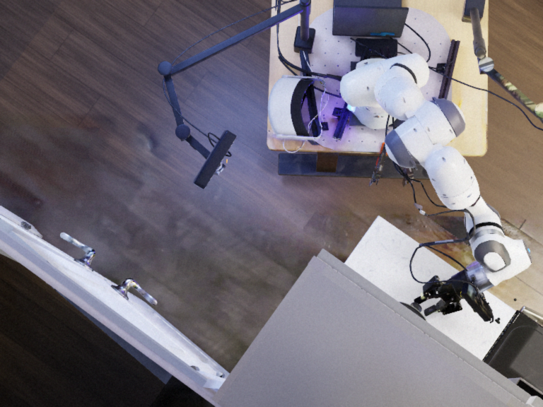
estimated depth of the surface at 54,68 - 4.7 m.
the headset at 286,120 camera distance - 3.8 m.
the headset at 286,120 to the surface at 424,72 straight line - 0.5 m.
